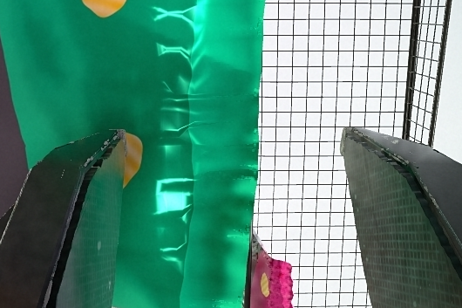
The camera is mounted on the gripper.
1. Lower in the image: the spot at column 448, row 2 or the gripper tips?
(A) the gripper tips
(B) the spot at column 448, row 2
A
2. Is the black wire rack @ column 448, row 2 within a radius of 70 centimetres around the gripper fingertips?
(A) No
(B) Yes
B
